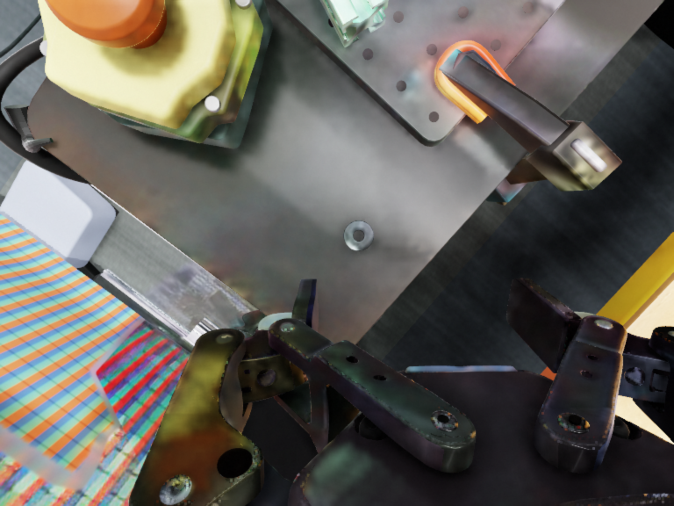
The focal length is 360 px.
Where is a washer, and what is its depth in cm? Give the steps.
Location: (354, 246)
Edge pixels: (347, 246), (369, 224)
Size in the image = sqrt((369 - 347)**2 + (246 - 224)**2) = 31 px
Actual size ~ 1.9 cm
Distance = focal length * actual size / size in the image = 360 * 1.9 / 31 = 22.1 cm
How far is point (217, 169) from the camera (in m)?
0.220
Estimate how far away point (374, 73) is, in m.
0.201
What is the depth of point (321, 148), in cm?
21.9
